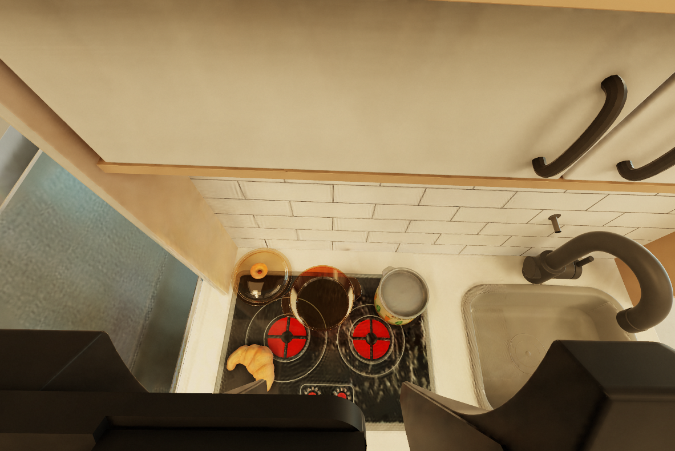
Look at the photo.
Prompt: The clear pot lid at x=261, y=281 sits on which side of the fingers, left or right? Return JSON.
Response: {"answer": "left"}

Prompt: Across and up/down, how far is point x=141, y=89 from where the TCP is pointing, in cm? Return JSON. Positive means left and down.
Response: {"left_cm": 9.0, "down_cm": -12.9}

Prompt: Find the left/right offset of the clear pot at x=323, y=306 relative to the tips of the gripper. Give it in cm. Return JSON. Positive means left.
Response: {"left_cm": 2.5}

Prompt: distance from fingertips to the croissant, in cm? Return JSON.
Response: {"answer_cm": 28.0}

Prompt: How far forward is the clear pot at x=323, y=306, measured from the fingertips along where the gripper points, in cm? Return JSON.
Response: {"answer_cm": 26.0}

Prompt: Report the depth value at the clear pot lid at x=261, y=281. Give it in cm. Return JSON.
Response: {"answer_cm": 44.4}

